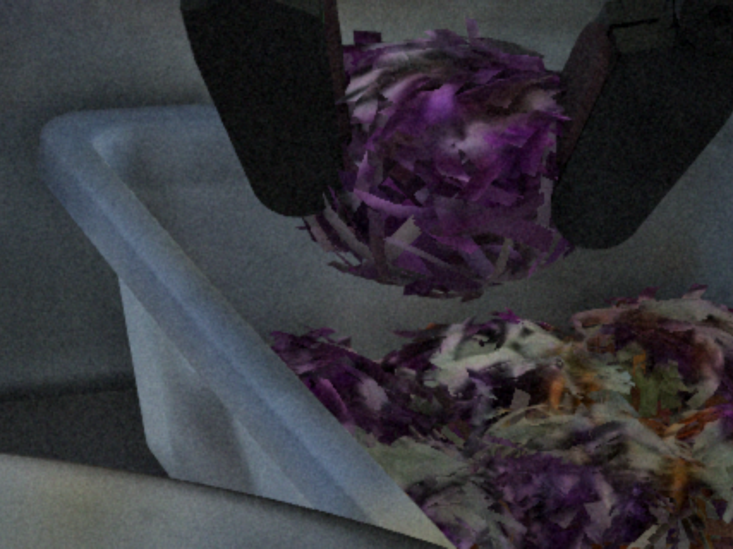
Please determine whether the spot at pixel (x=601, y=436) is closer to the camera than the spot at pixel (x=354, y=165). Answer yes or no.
No
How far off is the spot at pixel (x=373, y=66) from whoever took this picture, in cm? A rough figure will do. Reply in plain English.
58 cm or so.
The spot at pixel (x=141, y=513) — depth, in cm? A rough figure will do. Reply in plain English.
Maybe 59 cm.
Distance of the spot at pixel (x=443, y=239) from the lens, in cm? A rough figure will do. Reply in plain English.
Approximately 56 cm.
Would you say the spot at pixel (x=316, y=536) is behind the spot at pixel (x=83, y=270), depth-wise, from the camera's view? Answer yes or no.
No
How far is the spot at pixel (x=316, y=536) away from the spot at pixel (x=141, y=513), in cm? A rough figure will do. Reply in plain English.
Approximately 4 cm.
